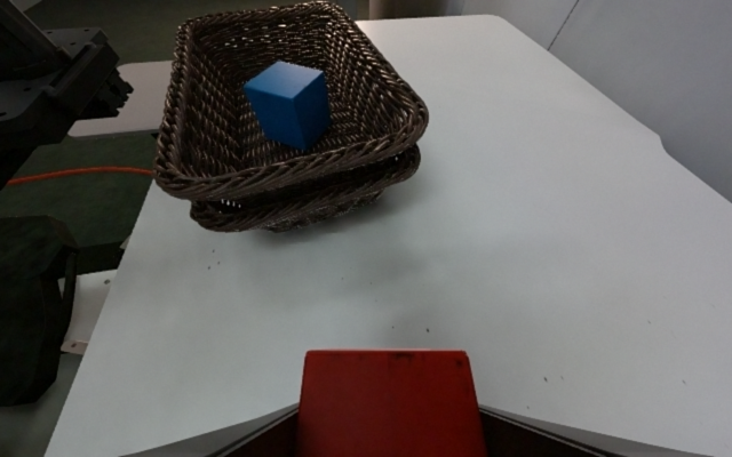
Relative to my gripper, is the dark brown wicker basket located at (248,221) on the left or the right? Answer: left
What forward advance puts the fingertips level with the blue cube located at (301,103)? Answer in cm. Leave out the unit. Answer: 12.6
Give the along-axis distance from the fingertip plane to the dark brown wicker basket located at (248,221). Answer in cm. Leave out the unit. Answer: 8.6
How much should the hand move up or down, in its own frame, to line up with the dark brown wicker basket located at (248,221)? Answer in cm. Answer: up by 6.0
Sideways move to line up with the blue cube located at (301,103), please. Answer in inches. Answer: left by 2.3
